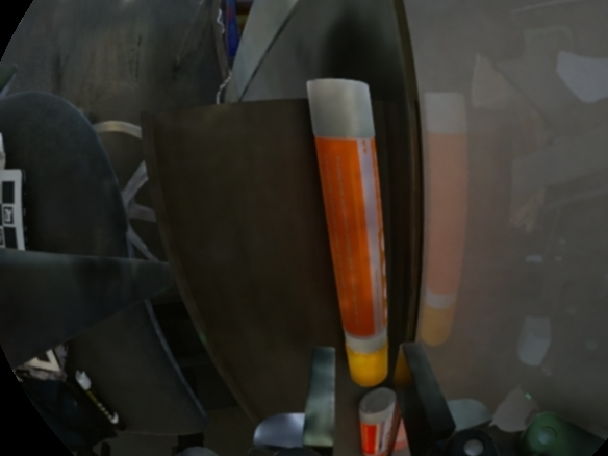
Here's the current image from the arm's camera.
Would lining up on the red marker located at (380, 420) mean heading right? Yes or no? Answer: Yes
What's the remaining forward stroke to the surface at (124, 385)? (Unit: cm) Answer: Around 5.5 cm
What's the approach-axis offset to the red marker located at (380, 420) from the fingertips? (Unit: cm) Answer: Around 1.8 cm
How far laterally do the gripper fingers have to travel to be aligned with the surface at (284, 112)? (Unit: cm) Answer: 2.6 cm left
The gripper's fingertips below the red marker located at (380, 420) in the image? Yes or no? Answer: No
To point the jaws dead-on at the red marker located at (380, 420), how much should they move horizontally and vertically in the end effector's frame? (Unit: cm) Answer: 1.7 cm right, 7.6 cm down
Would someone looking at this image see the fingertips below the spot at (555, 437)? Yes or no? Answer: No
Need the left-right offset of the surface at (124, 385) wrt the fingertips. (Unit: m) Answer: 0.256 m left
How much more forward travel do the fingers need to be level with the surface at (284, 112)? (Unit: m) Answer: Around 0.011 m
